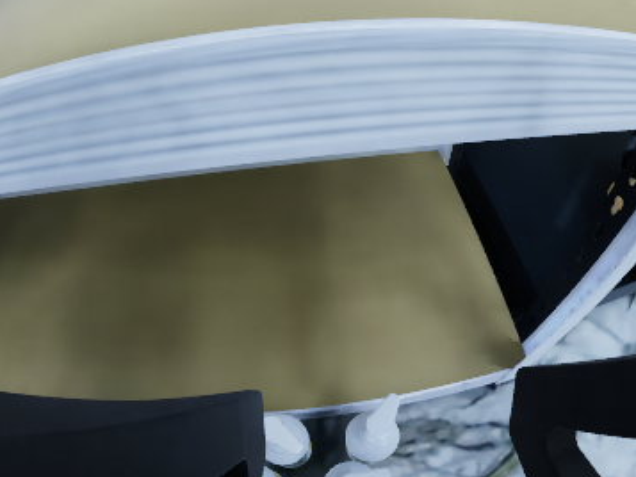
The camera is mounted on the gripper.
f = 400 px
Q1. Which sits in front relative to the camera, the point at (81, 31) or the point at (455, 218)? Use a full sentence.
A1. Of the point at (81, 31) and the point at (455, 218), the lower depth value goes to the point at (81, 31).

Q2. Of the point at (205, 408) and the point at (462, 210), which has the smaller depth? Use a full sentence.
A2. Between the point at (205, 408) and the point at (462, 210), the one that comes first in depth is the point at (205, 408).

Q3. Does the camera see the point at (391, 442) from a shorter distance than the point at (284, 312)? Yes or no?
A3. Yes.

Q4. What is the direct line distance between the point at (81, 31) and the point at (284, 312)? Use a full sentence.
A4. The point at (81, 31) and the point at (284, 312) are 426 millimeters apart.

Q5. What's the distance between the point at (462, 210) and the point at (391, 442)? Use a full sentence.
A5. Going straight from the point at (462, 210) to the point at (391, 442) covers 364 millimeters.

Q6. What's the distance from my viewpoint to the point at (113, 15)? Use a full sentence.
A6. The point at (113, 15) appears at a camera distance of 110 millimeters.

